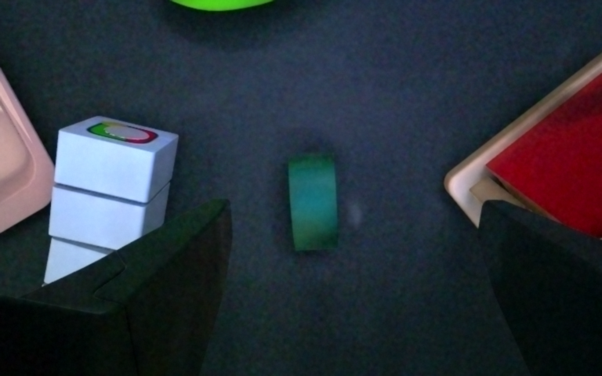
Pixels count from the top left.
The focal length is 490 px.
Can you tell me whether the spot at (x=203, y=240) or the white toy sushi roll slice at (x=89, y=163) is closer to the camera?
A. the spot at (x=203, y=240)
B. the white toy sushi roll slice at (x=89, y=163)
A.
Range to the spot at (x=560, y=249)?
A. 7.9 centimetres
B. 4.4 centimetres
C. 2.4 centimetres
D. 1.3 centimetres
A.
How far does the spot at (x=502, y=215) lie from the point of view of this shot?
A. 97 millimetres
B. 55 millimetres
A.
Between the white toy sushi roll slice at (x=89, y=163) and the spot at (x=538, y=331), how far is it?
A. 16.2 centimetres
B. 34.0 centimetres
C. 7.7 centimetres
A.
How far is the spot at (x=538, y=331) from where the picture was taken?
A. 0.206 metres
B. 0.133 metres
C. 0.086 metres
C.
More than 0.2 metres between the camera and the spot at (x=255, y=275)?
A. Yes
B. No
A.
